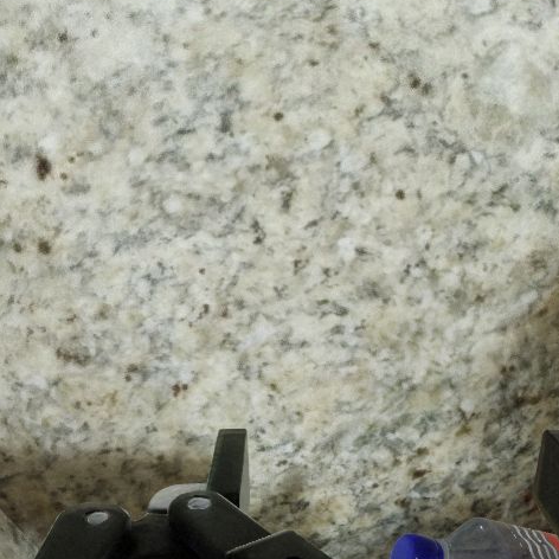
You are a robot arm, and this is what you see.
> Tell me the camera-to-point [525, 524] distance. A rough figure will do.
39cm
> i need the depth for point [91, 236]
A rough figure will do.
32cm
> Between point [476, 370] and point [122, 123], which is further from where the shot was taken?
Point [476, 370]
